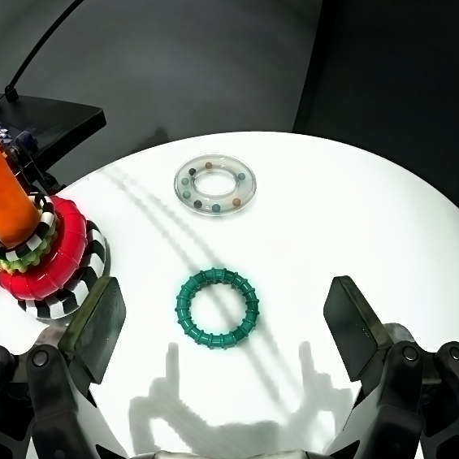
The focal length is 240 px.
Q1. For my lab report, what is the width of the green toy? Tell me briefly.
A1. About 60 millimetres, judging by the image.

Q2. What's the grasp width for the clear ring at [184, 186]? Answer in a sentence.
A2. It's about 80 millimetres across.

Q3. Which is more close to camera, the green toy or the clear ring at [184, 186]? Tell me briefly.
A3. Closer: the green toy

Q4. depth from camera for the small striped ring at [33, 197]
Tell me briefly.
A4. 137 millimetres from the camera.

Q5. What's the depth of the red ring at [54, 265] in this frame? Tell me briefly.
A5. 133 millimetres from the camera.

